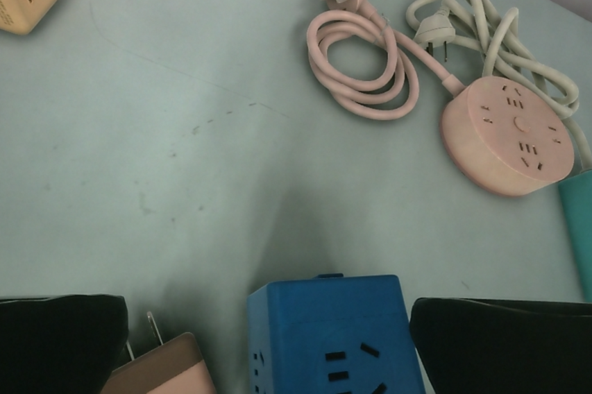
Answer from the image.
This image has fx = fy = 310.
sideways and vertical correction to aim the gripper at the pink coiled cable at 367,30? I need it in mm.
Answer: 82 millimeters to the right and 77 millimeters up
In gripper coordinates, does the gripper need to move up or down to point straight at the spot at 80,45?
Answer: Up
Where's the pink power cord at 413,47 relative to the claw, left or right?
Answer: Right
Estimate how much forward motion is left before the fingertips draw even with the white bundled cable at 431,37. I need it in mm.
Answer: 240 millimeters
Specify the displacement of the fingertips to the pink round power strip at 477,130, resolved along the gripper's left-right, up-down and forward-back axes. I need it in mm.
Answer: 151 millimeters to the right, 6 millimeters up and 166 millimeters forward
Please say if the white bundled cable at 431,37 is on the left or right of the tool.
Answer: Right
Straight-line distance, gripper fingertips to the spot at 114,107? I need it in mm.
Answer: 174 millimeters
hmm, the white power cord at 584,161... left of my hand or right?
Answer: Right
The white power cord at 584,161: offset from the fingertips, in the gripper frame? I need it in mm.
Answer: 279 millimeters to the right, 30 millimeters down and 202 millimeters forward
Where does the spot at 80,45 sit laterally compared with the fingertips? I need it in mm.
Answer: 132 millimeters to the left
